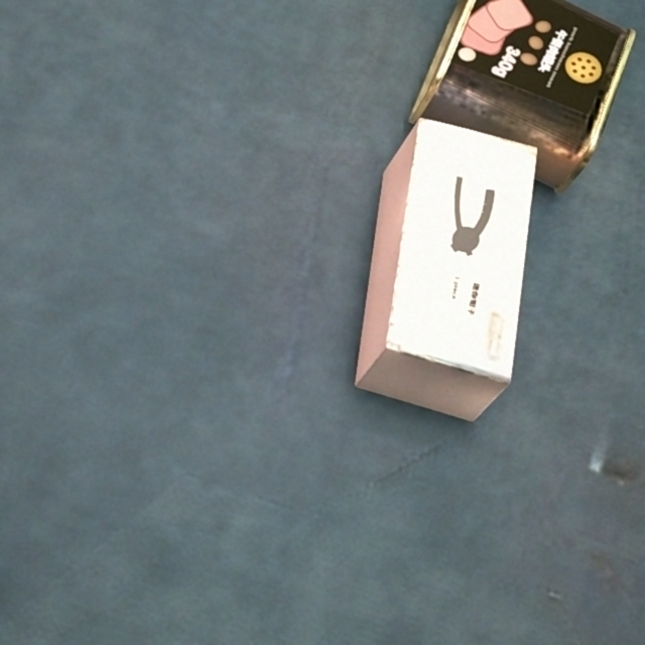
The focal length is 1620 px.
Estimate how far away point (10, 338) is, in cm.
74.7
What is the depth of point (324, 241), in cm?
81.3
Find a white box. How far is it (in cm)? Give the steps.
Position in the image: (415, 309)
Edge pixels: (429, 408), (467, 129)
Apparent size = √((467 - 429)² + (408 - 129)²) = 282 px
Actual size ≈ 13.8 cm
Depth = focal length × actual size / apparent size = 1620 × 13.8 / 282 = 79.3 cm
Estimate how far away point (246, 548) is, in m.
0.736
